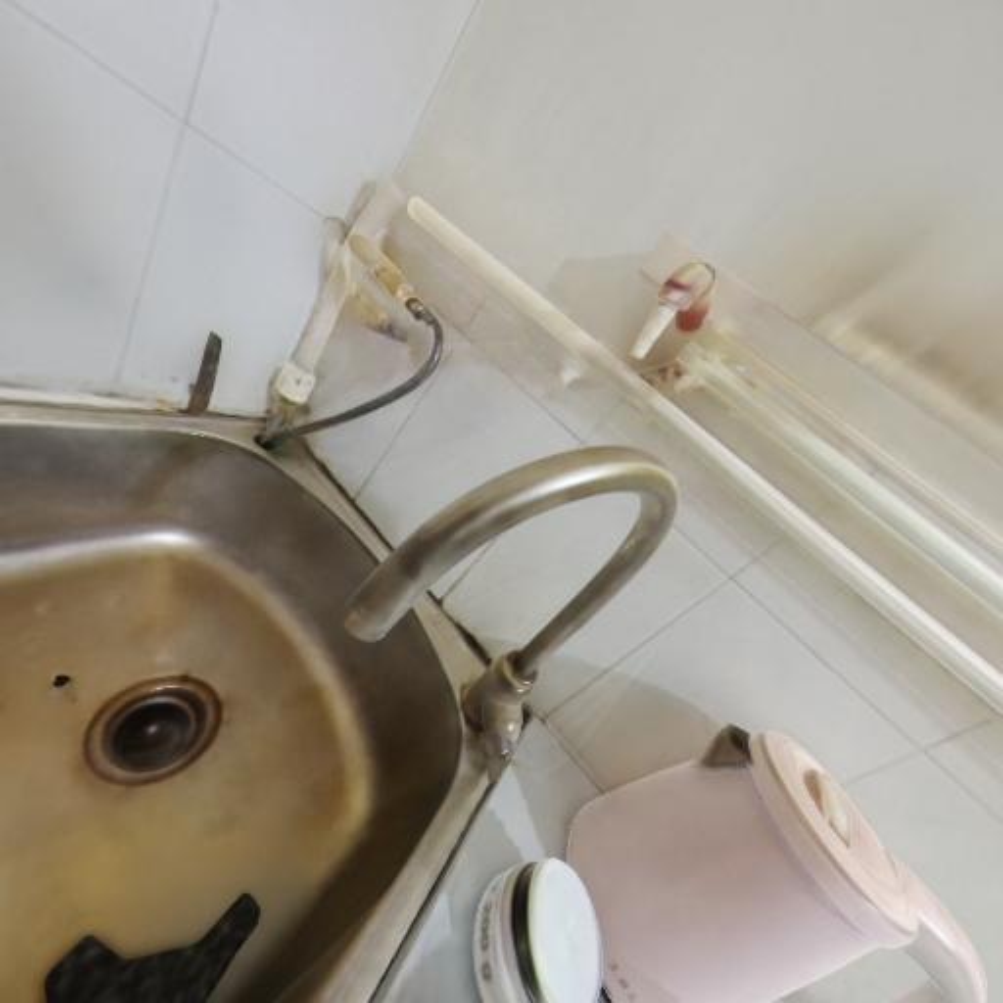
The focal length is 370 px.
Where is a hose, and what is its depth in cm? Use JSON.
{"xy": [433, 359], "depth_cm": 40.9}
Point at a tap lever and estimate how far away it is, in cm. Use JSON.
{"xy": [502, 747], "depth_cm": 36.2}
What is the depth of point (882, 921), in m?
0.222
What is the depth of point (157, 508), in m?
0.508
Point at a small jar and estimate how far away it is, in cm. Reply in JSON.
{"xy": [490, 974], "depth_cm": 24.3}
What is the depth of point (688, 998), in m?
0.268
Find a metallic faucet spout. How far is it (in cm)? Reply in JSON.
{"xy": [465, 527], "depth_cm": 15.0}
